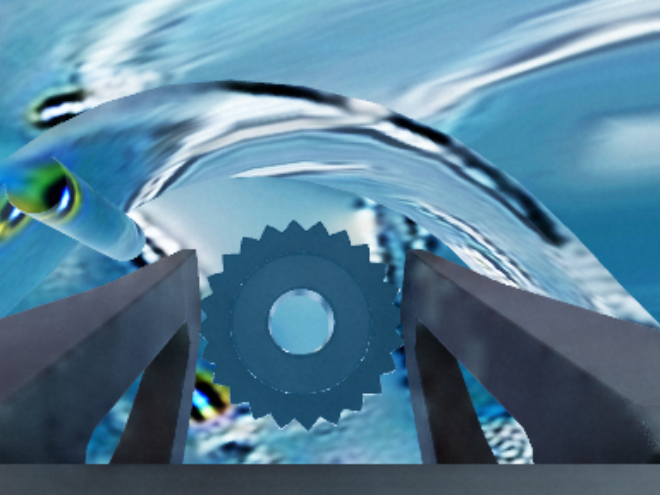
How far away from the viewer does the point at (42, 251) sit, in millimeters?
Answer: 135 millimeters
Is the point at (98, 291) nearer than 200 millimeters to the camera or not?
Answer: yes
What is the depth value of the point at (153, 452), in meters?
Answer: 0.098 meters
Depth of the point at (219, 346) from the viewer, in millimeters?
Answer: 127 millimeters
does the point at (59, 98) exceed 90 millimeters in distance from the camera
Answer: yes
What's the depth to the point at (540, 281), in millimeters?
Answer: 120 millimeters
